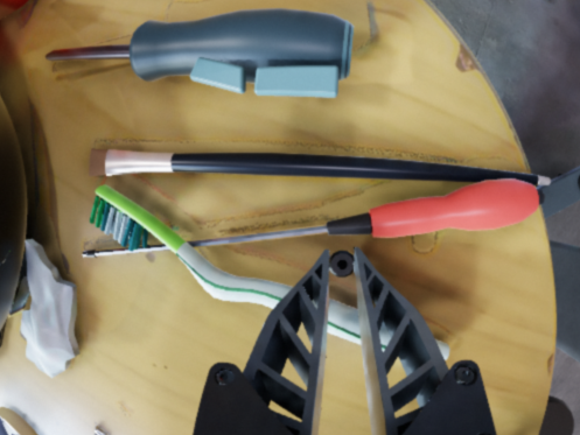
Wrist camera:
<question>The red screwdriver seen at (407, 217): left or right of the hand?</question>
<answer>right</answer>
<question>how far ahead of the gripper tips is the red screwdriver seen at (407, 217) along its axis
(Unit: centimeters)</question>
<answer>1.2 cm</answer>
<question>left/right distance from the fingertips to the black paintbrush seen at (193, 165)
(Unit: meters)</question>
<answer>left 0.065 m</answer>
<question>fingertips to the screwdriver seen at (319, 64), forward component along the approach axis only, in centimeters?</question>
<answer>3.4 cm</answer>
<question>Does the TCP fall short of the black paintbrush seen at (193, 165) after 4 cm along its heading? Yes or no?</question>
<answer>no</answer>
